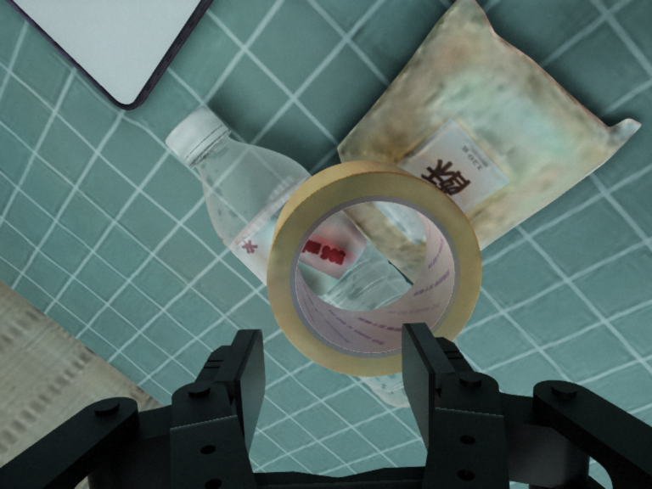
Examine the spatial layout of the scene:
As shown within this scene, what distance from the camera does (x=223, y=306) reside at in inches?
15.73

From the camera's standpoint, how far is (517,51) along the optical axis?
8.80 inches

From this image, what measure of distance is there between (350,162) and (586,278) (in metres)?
0.162

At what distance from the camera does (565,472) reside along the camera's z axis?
0.101 meters

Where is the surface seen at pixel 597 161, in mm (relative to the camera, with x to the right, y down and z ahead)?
(135, -41, 242)

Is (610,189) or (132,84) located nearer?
(610,189)

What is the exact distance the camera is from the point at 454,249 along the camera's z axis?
21.6 centimetres

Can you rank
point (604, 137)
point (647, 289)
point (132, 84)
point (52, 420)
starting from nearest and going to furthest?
point (604, 137)
point (647, 289)
point (132, 84)
point (52, 420)

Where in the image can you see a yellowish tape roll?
(360, 355)

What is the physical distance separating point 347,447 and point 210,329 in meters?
0.171

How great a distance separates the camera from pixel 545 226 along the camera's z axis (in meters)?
0.281

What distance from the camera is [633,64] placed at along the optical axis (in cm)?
22.5

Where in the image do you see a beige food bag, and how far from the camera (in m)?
[496, 153], 0.238 m

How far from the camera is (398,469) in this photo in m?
0.084

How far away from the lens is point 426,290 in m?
0.253

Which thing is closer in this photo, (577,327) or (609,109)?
(609,109)

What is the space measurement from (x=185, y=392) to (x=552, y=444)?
79mm

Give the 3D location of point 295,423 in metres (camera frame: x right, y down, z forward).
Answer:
(-0.029, 0.168, 0.459)

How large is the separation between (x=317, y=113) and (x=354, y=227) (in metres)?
0.070
